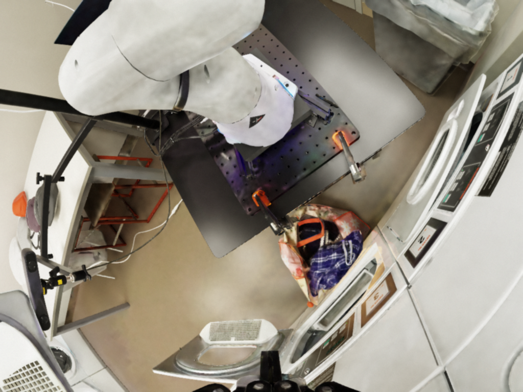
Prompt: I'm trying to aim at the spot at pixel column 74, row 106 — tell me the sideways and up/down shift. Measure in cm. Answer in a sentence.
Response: The offset is 21.7 cm to the left and 21.5 cm up.

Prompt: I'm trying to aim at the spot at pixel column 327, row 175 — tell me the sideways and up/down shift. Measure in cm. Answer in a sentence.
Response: The offset is 13.3 cm to the right and 18.6 cm up.

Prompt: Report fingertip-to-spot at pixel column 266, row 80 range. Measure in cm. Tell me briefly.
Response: Something like 41.1 cm.

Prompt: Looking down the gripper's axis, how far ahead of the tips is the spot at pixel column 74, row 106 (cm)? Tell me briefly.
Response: Roughly 7.5 cm.

